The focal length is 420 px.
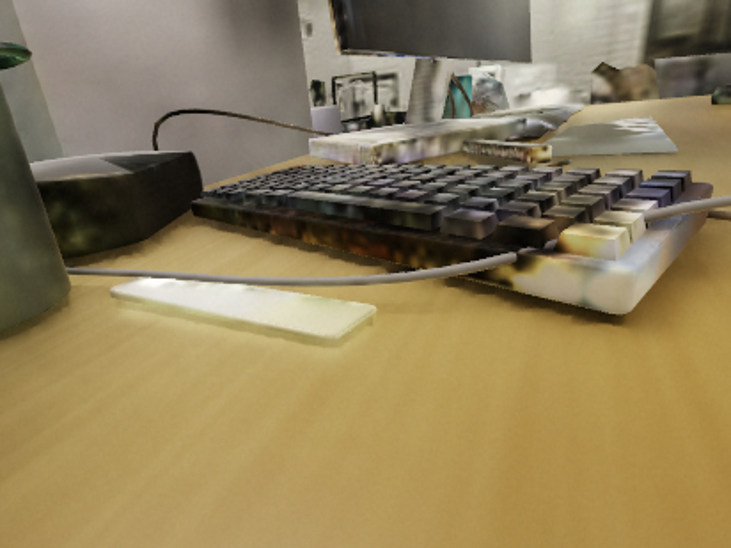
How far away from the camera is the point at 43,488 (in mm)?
101

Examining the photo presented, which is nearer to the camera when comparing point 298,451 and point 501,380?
point 298,451

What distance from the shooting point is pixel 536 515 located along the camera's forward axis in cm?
9.7

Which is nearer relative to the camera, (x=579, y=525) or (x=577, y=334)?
(x=579, y=525)

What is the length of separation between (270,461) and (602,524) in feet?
0.243

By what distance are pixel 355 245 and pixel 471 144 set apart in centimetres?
35.7

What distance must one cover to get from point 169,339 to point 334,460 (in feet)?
0.323

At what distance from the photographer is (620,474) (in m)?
0.107

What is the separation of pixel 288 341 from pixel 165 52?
2.082 feet

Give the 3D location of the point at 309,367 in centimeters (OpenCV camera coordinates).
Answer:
(-2.2, 3.3, 14.8)

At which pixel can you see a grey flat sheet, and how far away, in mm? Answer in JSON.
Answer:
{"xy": [644, 130], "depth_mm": 561}

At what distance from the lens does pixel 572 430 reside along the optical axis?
0.394 ft

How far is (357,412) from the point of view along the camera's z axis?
12.7 cm

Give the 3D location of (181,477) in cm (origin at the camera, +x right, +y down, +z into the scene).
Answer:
(-4.9, 5.3, 10.5)

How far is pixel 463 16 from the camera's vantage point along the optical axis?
1.780 feet

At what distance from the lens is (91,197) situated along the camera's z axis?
0.264 m

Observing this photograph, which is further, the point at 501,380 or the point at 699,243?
the point at 699,243

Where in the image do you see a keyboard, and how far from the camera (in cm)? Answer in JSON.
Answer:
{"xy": [384, 215], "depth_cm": 22.4}

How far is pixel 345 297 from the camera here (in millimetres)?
199
